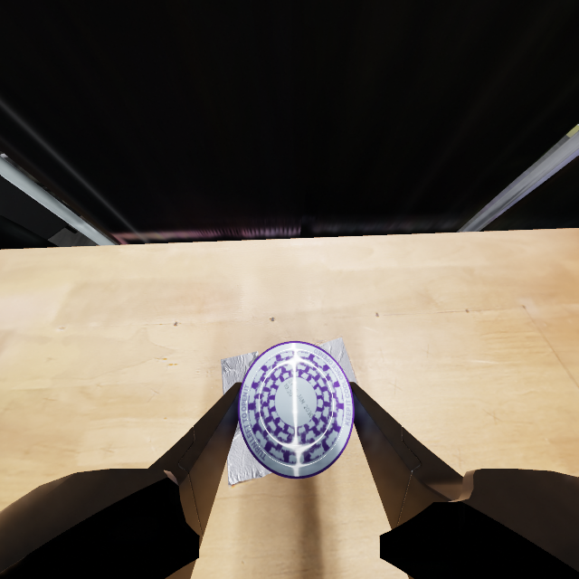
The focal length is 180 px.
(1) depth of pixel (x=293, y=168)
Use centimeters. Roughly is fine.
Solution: 42 cm.
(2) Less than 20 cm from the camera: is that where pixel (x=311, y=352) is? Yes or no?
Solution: Yes.
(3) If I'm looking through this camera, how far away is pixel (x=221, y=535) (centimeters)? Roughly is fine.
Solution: 17 cm.
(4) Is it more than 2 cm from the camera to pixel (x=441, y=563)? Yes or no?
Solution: No.
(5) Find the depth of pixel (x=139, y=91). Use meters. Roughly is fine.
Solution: 0.31 m.
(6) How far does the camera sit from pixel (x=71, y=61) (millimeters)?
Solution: 291 mm.
